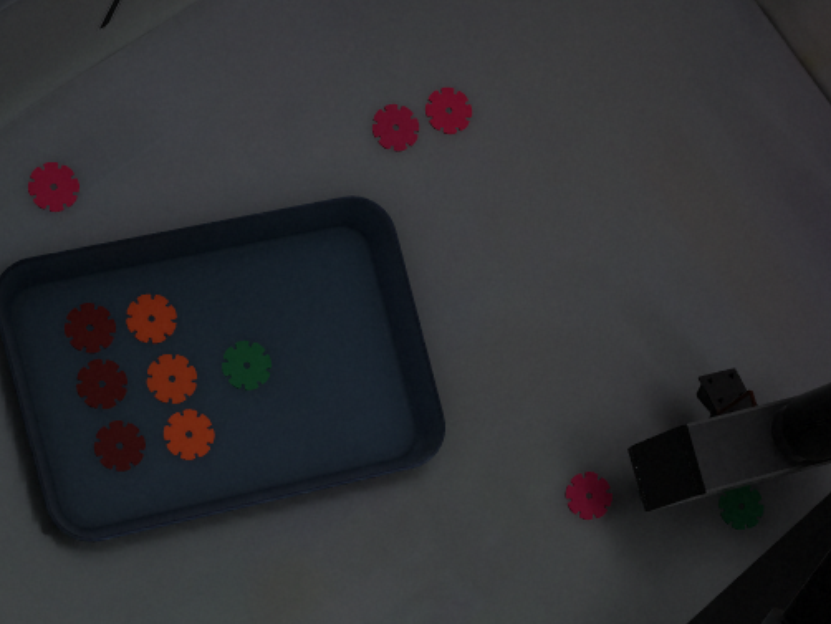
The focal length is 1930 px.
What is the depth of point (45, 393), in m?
1.259
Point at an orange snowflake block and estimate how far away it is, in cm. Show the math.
Pixel: (163, 381)
Edges: (147, 379), (192, 379)
Span in pixels = 192 - 147 = 45 px
Actual span ≈ 2.9 cm
Distance from the camera = focal length * actual span / span in pixels = 1930 * 2.9 / 45 = 124.4 cm
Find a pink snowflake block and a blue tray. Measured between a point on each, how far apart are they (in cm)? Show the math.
Pink snowflake block: pixel (394, 118), depth ≈ 134.0 cm
Blue tray: pixel (345, 321), depth ≈ 131.2 cm
Gap in the image plane ≈ 14.8 cm
Depth gap = 134.0 - 131.2 = 2.8 cm
Total distance = sqrt(gap in the image plane^2 + depth gap^2) = sqrt(14.8^2 + 2.8^2) = 15.1 cm
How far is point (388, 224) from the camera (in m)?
1.294
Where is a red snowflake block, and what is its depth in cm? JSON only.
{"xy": [80, 335], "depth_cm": 126.7}
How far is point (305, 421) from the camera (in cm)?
129.7
